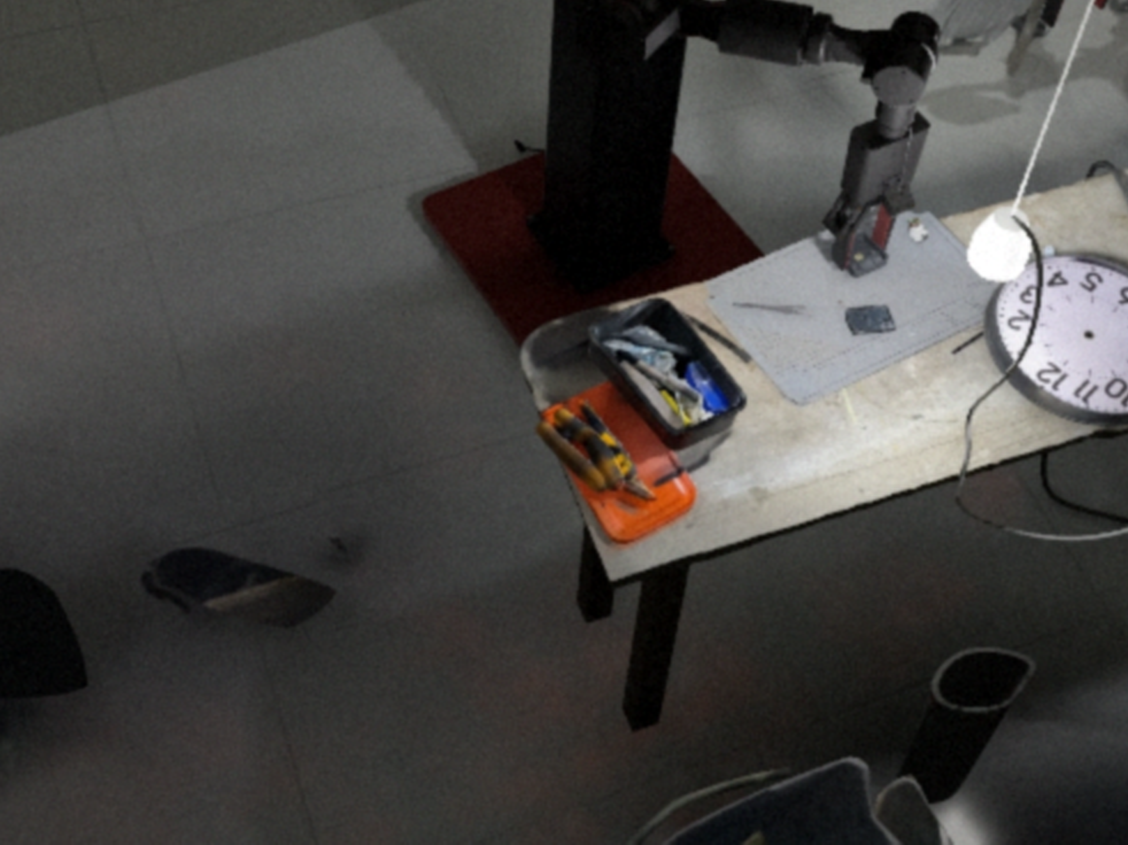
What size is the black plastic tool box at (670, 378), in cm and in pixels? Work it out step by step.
True size ≈ 19.5 cm
Opposite edges: (615, 312), (716, 433)
Size in pixels = √((716 - 615)² + (433 - 312)²) = 158 px
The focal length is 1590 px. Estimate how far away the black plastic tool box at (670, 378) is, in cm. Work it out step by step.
Depth = focal length × true size / size in pixels = 1590 × 19.5 / 158 = 196.2 cm
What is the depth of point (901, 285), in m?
2.066
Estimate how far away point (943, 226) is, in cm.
214.0
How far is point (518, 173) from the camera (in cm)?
285.6
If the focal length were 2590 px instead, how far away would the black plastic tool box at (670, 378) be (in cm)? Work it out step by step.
Depth = focal length × true size / size in pixels = 2590 × 19.5 / 158 = 319.7 cm
